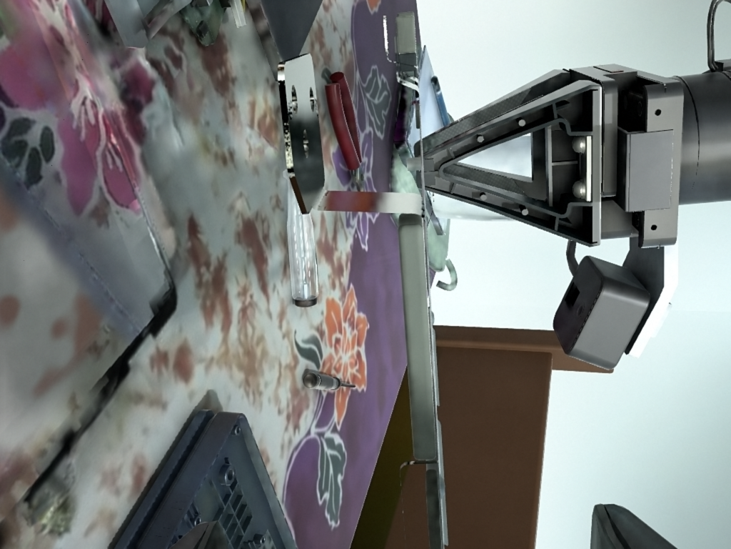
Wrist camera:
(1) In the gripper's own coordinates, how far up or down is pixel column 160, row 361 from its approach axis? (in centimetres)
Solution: The up/down offset of pixel column 160, row 361 from the tool axis, in the gripper's frame, is 8.0 cm down.
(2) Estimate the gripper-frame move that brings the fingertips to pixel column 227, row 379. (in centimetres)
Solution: In the end effector's own frame, reaching pixel column 227, row 379 takes a move of 8.2 cm to the left, 11.6 cm down and 23.0 cm forward.
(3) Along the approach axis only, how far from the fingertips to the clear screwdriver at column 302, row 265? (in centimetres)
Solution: About 31.1 cm, forward only.
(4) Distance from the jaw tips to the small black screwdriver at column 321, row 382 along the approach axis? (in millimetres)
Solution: The small black screwdriver at column 321, row 382: 312 mm.
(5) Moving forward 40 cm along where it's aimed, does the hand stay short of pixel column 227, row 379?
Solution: no
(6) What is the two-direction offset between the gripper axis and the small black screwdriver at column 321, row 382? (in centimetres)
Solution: Move 4.3 cm to the left and 16.8 cm down.
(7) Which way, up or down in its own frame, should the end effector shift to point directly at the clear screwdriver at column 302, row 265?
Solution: It's down.
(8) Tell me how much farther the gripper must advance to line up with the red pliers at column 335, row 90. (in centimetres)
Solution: About 40.4 cm, forward only.
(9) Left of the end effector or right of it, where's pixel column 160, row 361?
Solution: That's left.
